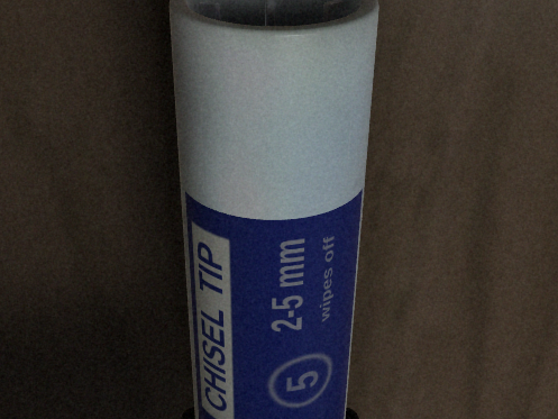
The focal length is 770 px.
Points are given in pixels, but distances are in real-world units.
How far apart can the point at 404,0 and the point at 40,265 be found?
7.1 cm

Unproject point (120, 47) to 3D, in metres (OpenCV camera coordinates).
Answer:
(-0.022, -0.022, 0.106)

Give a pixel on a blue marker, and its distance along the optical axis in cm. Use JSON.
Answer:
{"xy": [275, 125], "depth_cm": 6.1}

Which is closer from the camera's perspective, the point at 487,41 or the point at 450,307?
the point at 487,41

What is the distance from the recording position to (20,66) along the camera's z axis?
0.107 meters

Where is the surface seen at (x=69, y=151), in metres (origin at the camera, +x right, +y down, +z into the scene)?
(-0.031, -0.009, 0.114)

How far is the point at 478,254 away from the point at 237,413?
0.202 ft

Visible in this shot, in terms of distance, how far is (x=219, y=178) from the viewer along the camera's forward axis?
0.065 m

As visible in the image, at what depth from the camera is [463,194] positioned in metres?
0.119

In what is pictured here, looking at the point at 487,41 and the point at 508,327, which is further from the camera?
the point at 508,327

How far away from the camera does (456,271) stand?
12.8cm

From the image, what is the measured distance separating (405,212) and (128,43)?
4.9 centimetres

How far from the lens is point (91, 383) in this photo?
142 millimetres

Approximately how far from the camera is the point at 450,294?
0.131 metres

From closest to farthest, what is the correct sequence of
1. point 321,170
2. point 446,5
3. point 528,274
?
point 321,170
point 446,5
point 528,274

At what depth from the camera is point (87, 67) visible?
0.351ft

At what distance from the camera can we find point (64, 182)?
0.118 m

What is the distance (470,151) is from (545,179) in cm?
1.3
